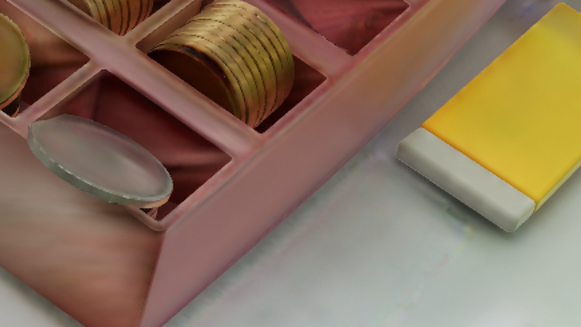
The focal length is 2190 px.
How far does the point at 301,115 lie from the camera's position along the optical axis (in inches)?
13.76

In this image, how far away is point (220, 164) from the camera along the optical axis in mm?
341

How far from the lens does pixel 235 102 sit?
34.6cm

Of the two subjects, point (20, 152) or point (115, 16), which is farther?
point (115, 16)

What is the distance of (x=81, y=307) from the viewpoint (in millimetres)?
343

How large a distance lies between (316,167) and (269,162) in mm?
24

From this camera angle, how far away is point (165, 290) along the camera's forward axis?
34.0 cm

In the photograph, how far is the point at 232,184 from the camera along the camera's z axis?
1.113 ft

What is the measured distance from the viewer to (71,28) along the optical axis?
0.349 meters

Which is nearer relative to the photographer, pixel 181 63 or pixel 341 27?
pixel 181 63

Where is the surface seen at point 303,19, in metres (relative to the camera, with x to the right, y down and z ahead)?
(0.002, -0.026, 0.389)

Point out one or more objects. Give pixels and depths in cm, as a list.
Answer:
- yellow rectangular block (484, 164): 38.7 cm

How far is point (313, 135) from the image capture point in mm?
360

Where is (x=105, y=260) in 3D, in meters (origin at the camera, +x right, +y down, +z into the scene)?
(-0.028, 0.015, 0.334)

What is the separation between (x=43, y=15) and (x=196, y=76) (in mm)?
27

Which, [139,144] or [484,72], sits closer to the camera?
[139,144]

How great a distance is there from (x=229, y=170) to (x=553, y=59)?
0.098m
